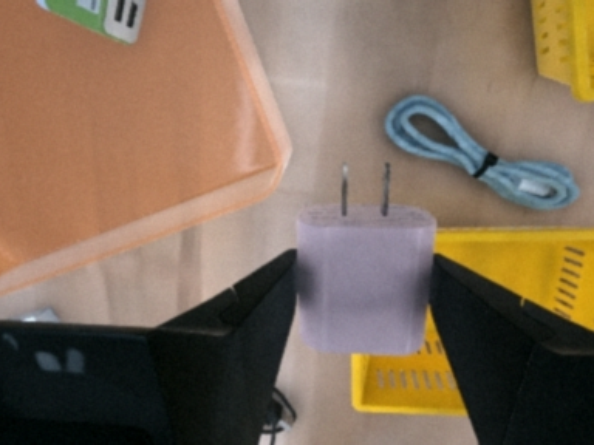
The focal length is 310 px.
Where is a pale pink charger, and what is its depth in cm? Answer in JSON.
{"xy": [337, 272], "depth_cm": 9.3}
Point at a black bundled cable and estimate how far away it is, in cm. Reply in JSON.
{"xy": [282, 419], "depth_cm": 24.6}
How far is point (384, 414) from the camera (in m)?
0.259
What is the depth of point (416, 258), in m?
0.090
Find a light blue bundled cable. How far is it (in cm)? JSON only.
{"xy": [551, 183], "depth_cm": 18.1}
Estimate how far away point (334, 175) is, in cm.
20.8
